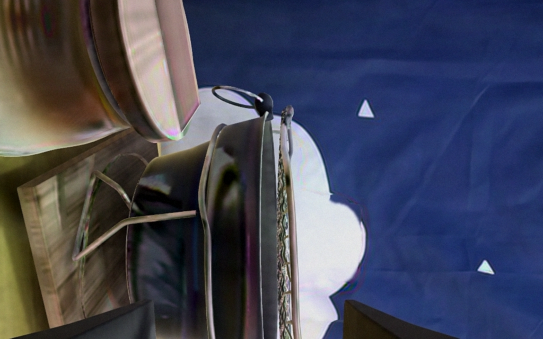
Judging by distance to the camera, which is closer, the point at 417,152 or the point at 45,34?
the point at 45,34

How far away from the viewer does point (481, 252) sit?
575mm

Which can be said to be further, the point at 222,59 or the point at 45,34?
the point at 222,59

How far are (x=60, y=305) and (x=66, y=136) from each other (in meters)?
0.136

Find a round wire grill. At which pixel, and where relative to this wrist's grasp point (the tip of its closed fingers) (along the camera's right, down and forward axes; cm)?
(294, 278), offset (1.8, 1.6, 10.7)

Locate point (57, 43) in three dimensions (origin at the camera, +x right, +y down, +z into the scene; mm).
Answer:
(-85, -50, 168)

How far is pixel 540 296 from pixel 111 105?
62.3cm

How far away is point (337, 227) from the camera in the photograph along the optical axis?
56.6 centimetres

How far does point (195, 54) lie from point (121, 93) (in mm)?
412

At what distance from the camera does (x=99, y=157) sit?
33.3cm

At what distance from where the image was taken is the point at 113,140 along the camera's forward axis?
1.199ft

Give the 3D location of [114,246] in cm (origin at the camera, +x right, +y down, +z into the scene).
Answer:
(-13.2, 6.5, 35.6)

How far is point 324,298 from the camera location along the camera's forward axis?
0.563m

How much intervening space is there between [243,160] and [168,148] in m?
0.305

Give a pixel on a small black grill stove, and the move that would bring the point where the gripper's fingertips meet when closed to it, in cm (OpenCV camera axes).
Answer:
(211,255), offset (-3.2, 1.3, 15.3)

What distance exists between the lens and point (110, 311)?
9.6 centimetres

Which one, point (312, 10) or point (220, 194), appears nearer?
point (220, 194)

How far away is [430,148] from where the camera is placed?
56.7 cm

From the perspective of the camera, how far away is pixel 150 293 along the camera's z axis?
29.9 cm
